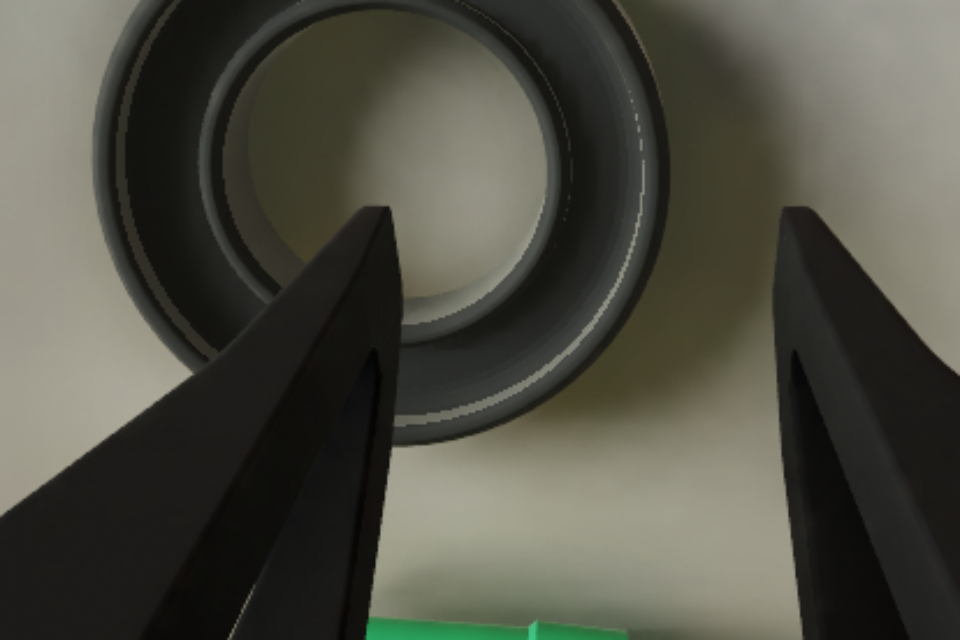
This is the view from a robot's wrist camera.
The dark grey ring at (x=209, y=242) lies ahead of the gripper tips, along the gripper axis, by 1 inch.
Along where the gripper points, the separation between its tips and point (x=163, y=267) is 1 inch.
